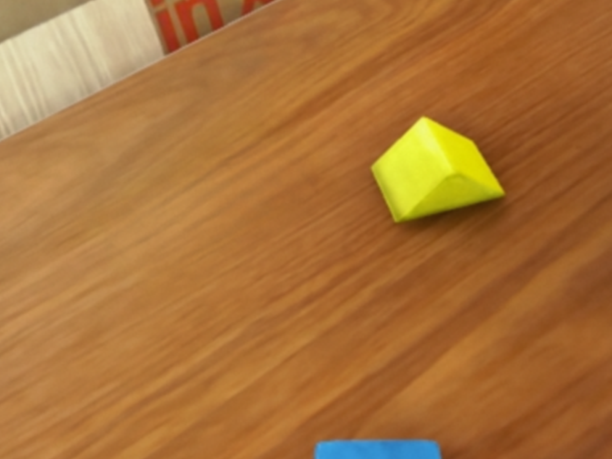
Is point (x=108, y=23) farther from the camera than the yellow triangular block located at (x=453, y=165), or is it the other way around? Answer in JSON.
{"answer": "point (x=108, y=23)"}

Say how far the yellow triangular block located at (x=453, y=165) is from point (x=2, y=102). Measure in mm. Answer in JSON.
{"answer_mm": 205}

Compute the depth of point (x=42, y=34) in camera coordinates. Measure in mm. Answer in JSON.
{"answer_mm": 349}

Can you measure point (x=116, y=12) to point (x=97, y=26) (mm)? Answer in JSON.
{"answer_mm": 11}

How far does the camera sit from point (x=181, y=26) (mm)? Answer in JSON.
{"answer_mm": 388}

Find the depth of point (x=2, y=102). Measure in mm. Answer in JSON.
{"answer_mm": 350}

